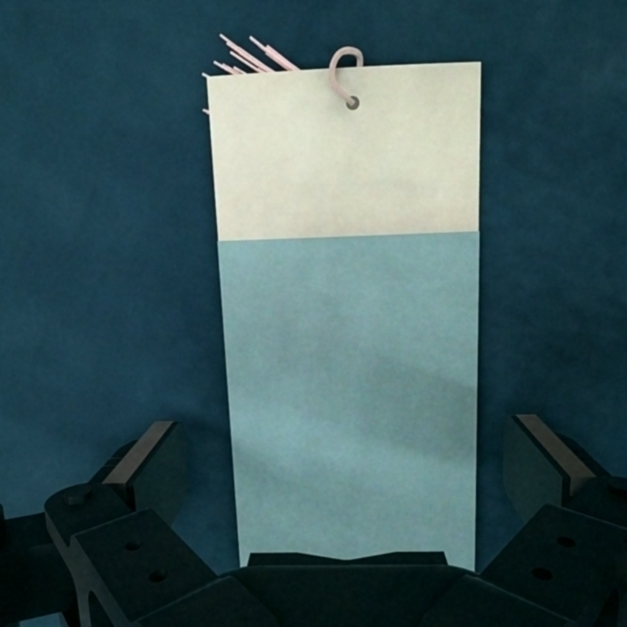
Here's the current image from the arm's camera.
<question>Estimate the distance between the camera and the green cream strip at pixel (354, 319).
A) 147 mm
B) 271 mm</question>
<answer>A) 147 mm</answer>
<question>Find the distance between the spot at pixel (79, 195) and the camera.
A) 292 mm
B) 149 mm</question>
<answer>B) 149 mm</answer>
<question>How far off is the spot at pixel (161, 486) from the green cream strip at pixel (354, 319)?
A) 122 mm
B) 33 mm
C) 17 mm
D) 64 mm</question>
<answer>D) 64 mm</answer>
